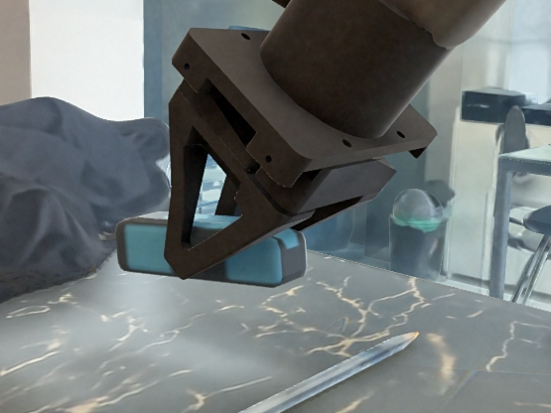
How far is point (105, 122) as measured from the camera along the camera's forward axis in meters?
0.599

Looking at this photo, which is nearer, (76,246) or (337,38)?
(337,38)

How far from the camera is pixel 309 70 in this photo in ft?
0.860

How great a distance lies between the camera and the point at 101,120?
1.960 ft

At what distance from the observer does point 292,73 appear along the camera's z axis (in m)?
0.266

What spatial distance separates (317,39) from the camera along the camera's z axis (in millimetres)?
258

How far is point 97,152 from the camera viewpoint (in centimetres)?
55.3

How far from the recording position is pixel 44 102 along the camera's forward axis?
54.1 centimetres

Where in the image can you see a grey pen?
(390, 346)

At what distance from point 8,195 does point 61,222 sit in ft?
0.114

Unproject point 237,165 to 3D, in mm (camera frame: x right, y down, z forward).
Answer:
(-13, -15, 275)

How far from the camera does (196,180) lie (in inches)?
12.27

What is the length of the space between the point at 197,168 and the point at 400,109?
0.275 ft

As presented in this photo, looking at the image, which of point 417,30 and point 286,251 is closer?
point 417,30

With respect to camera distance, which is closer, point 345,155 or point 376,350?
point 345,155

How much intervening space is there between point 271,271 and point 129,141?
1.025 ft

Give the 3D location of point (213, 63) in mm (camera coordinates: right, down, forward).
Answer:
(-20, -47, 256)

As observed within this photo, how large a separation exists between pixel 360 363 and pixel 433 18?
0.168 metres
